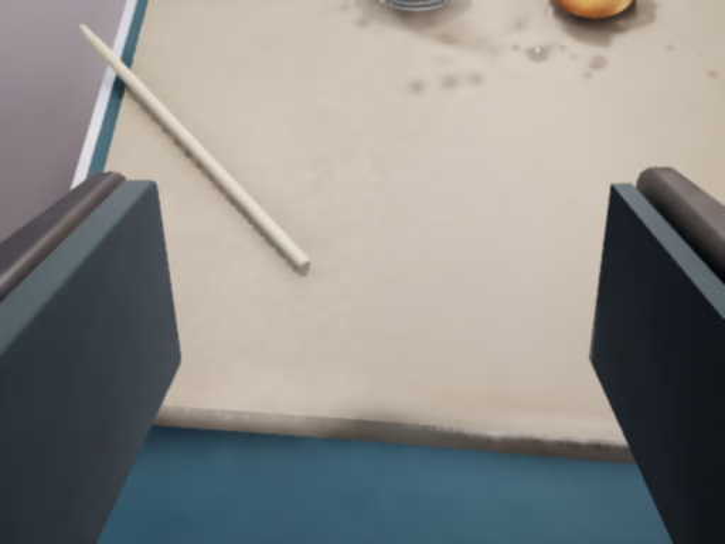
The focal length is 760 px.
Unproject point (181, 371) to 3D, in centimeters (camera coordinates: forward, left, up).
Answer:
(23.2, 5.5, -3.1)

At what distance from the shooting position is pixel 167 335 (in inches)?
3.13

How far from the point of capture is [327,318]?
237mm

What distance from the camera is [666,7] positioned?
29.1 centimetres

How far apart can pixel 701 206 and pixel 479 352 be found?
0.546ft

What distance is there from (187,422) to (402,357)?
68 mm

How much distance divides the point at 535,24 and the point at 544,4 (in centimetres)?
1.2

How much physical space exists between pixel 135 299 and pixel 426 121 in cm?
21.6

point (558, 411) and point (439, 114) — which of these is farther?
point (439, 114)

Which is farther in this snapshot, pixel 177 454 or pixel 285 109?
pixel 285 109

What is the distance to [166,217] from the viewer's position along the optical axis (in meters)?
0.26

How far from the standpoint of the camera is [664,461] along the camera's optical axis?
60 millimetres

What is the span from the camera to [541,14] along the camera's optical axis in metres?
0.29

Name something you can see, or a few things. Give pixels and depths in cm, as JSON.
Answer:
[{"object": "cream-white stick", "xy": [94, 40], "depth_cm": 30.3}]

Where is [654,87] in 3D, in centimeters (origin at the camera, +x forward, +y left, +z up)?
(27.2, -10.5, 6.7)

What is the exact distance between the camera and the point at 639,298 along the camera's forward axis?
0.216 ft

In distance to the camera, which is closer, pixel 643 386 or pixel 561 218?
pixel 643 386

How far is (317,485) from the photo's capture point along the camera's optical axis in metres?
0.22
